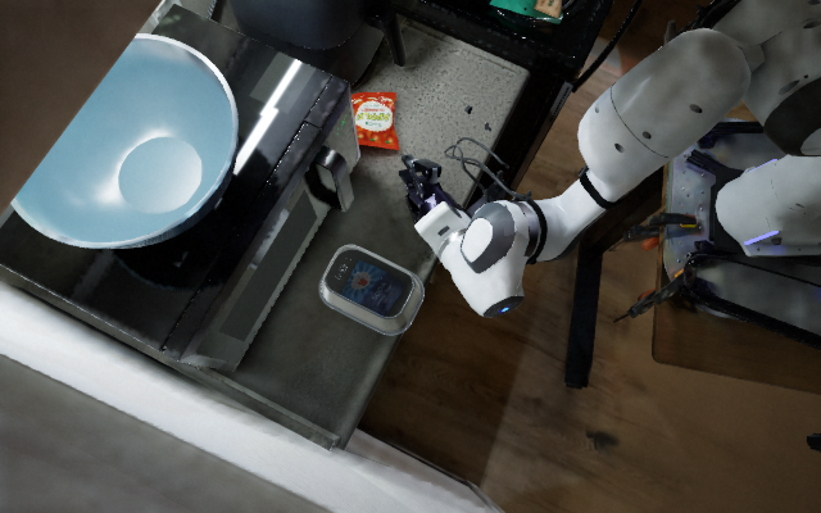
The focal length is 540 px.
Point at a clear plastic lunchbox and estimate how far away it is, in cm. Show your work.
Position in the image: (362, 272)
Opposite edges: (325, 267), (416, 312)
Size in the image = sqrt((416 - 325)^2 + (312 - 267)^2) = 102 px
Real size ≈ 19.3 cm
Depth = focal length * real size / size in the image = 540 * 19.3 / 102 = 102.2 cm
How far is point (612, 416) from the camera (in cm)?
181.6
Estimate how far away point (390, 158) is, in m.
1.100
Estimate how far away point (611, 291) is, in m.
1.930
